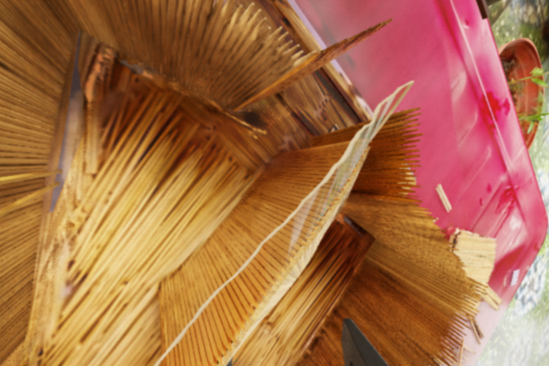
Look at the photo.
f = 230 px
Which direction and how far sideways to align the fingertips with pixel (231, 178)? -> left by 1.1 inches
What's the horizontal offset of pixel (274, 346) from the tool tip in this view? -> left by 0.3 inches
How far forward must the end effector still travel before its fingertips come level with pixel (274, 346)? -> 0.6 inches
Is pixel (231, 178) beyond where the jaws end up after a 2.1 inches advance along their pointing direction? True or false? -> false
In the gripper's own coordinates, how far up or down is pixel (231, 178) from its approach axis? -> up by 2.4 inches
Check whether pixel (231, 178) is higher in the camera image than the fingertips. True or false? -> true
